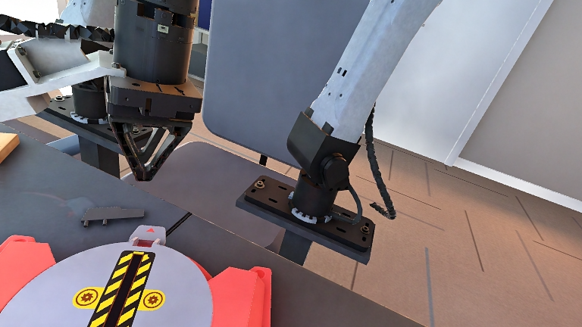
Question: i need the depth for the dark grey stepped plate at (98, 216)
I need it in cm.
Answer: About 35.8 centimeters

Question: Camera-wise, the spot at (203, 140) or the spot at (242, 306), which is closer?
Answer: The spot at (242, 306)

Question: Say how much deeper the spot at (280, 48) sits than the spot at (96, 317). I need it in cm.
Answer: About 65.3 centimeters

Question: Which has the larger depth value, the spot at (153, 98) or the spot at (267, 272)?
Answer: The spot at (267, 272)

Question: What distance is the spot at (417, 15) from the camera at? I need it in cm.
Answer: About 31.1 centimeters

